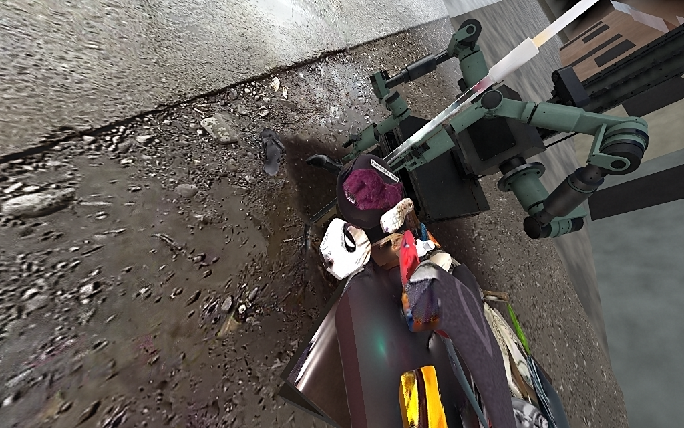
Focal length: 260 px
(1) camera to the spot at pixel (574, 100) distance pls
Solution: 0.841 m.
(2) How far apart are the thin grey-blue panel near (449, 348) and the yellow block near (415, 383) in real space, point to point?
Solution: 0.226 m.
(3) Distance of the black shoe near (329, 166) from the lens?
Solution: 1.343 m.
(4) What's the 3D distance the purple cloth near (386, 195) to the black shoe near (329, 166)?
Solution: 0.723 m.
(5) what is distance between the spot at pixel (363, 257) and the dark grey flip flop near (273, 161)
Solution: 0.734 m.
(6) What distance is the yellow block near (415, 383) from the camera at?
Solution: 0.360 m.
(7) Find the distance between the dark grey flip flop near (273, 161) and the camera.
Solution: 1.154 m.
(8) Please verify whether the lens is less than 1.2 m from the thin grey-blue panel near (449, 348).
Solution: Yes.
